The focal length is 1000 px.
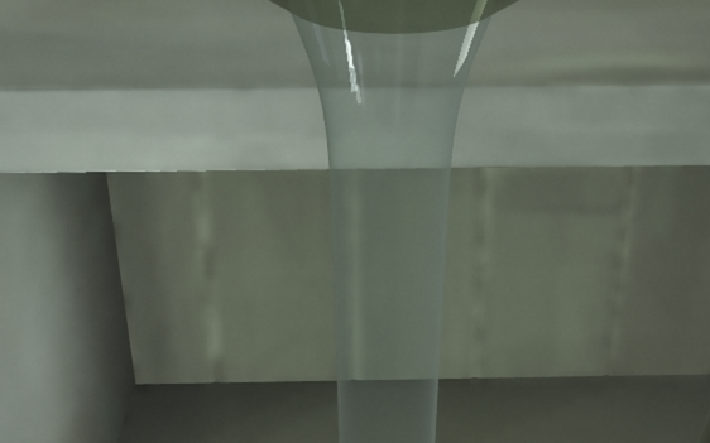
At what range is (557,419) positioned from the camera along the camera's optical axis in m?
0.469

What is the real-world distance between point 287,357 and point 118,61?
0.360 meters

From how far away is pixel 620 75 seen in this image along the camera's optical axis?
0.138 metres

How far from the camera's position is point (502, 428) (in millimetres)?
464

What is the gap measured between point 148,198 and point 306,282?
8.3cm

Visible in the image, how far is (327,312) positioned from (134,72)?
0.348 meters

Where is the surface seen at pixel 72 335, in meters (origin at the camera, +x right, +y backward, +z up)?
(-0.110, -0.391, -0.044)

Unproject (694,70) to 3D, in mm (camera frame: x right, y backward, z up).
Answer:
(48, -140, 21)

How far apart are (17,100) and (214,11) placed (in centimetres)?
4.5

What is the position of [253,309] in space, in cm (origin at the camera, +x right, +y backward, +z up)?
(-4.9, -48.1, -4.3)

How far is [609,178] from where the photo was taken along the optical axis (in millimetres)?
451

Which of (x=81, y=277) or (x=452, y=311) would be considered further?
(x=452, y=311)

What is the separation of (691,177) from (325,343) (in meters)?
0.191

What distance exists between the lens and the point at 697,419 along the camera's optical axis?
0.467 metres

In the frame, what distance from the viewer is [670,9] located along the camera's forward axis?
0.555ft

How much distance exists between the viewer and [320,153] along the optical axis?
0.138 metres

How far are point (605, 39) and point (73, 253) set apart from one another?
0.287 metres

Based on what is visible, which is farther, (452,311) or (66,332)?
(452,311)

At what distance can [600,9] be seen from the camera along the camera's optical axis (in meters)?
0.169

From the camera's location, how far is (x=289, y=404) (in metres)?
0.483

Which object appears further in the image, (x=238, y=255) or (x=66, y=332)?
(x=238, y=255)
